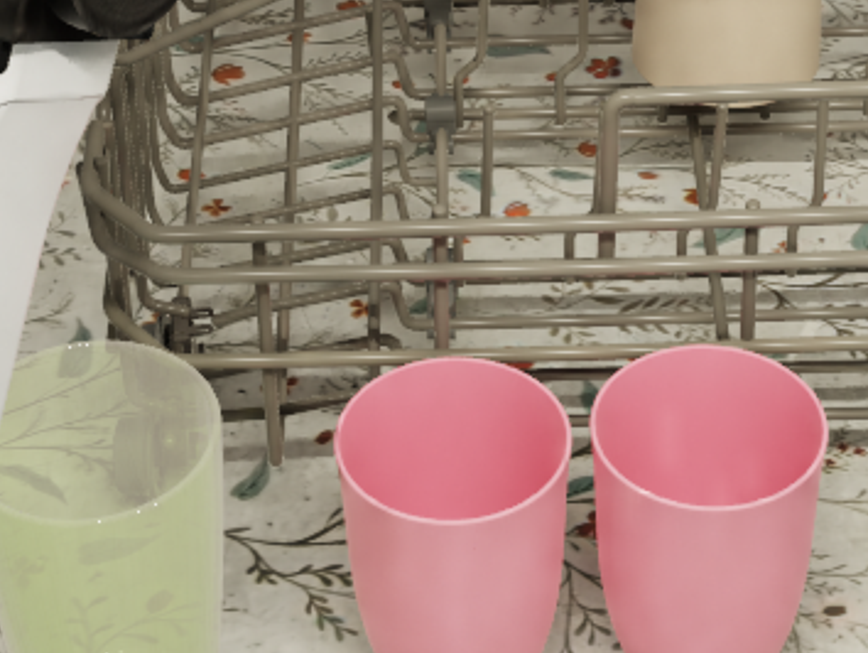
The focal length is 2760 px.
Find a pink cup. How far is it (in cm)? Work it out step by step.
Position in the image: (700, 519)
Edge pixels: (596, 526), (816, 512)
Apparent span = √((816 − 596)² + (526 − 512)²) = 220 px
Actual span ≈ 7.4 cm
Distance = focal length × actual span / apparent span = 2760 × 7.4 / 220 = 92.8 cm
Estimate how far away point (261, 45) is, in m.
1.285
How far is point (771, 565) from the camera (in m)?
0.916
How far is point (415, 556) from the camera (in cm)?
90.2
